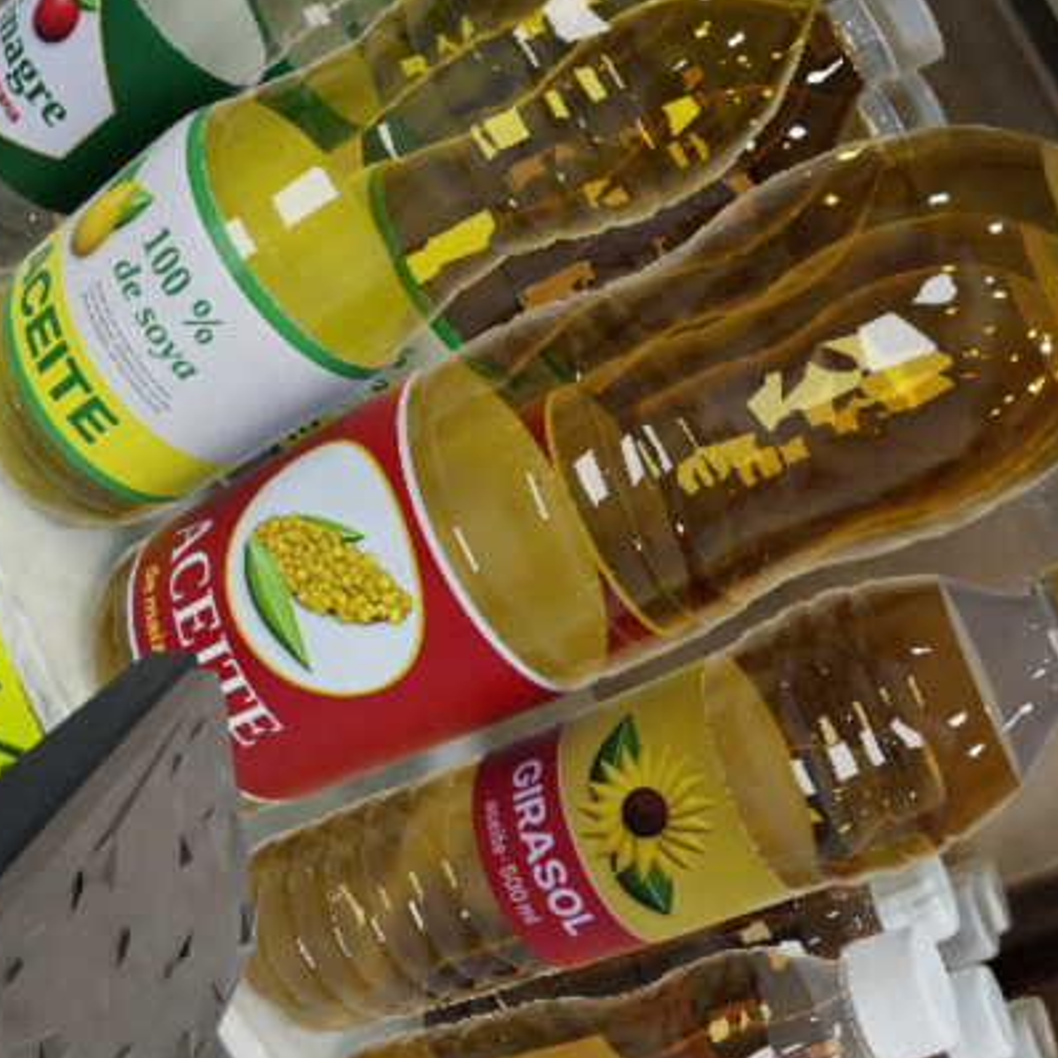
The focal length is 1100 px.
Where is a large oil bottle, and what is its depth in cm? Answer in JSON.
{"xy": [562, 514], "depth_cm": 20.0}
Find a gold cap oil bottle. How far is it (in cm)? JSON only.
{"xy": [610, 822], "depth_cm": 21.1}
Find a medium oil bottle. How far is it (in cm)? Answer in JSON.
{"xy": [203, 322], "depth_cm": 21.6}
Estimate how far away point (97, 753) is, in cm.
6.0
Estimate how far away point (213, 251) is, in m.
0.210
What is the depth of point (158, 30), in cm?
21.7
